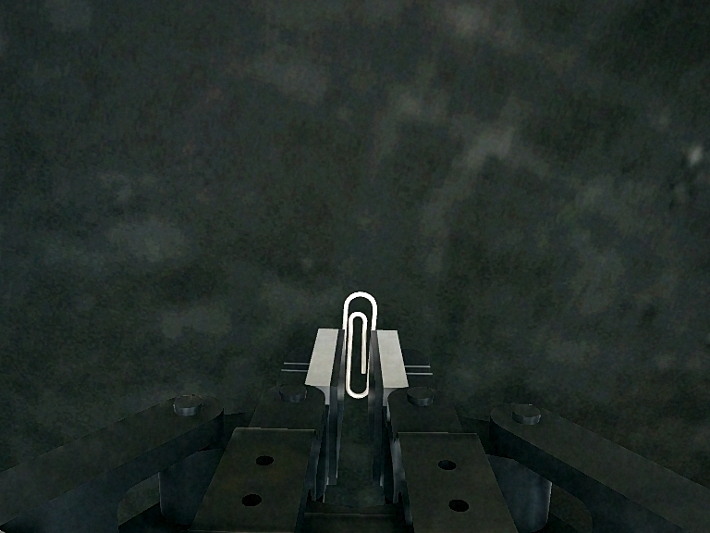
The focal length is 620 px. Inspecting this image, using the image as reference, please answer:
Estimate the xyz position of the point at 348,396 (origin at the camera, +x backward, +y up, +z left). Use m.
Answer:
(-0.174, -0.037, 0.002)

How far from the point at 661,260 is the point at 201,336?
0.125 m

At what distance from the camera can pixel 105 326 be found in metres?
0.170

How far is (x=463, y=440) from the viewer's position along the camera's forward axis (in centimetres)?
9.2

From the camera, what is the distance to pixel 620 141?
15.6cm

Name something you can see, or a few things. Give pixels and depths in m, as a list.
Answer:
- paper clip (348,379): 0.161 m

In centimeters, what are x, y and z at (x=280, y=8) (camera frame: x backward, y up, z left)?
(-14.9, 6.2, 1.8)

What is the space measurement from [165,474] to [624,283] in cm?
12.3

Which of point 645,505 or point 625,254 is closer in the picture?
point 645,505

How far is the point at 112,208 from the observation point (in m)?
0.162

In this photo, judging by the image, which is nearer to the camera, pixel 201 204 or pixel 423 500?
pixel 423 500

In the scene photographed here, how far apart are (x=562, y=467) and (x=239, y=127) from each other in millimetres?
108

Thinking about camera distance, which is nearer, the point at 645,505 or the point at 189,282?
the point at 645,505

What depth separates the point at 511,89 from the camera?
0.502 feet

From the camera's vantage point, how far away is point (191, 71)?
153 mm

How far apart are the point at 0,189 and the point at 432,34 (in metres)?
0.117

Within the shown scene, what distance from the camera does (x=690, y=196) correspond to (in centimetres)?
15.9

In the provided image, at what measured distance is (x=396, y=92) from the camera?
154 millimetres
